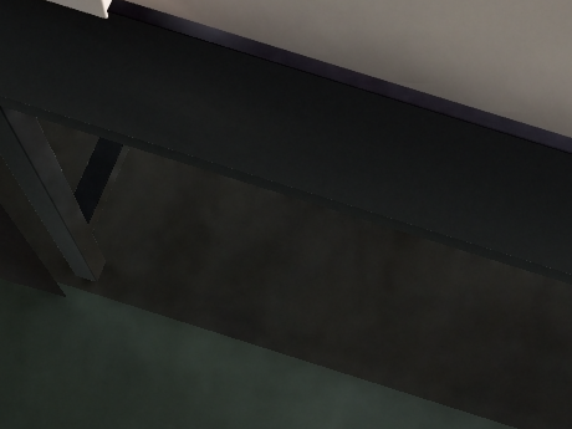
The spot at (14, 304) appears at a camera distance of 1.40 metres.
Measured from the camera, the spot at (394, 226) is 0.72 metres away.
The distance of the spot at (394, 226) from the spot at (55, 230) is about 0.65 metres.
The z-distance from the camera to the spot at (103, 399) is 1.35 metres.
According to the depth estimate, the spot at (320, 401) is 1.37 metres from the camera.
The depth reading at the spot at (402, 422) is 1.36 metres.
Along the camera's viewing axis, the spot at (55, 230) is 1.21 metres out.
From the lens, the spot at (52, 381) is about 1.36 metres away.
